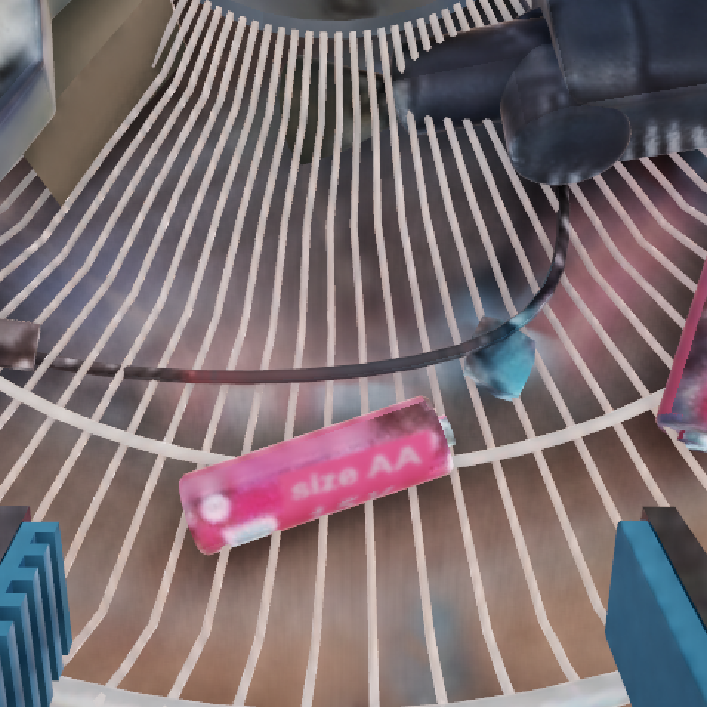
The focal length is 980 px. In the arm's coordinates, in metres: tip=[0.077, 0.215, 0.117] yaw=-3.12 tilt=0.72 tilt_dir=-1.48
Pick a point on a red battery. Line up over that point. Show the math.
Red battery: pixel (413, 445)
Where the gripper would land: (358, 604)
Error right in the image ≈ 0.010 m
Error up in the image ≈ 0.024 m
Image right, in the arm's axes = (cos(yaw), sin(yaw)) = (cos(-3.12), sin(-3.12)) = (-1.000, -0.022)
Image up, in the arm's axes = (-sin(yaw), cos(yaw)) = (0.022, -1.000)
Move = error right × image right + error up × image up = 0.010 × (-1.000, -0.022) + 0.024 × (0.022, -1.000) = (-0.009, -0.024) m
Target = tip + move = (0.077, 0.215) + (-0.009, -0.024) = (0.068, 0.191) m
Length of the move = √((-0.009)² + (-0.024)²) = 0.026 m
Lined up before moving (within 0.02 m)? 0.026 ≥ 0.02, so no
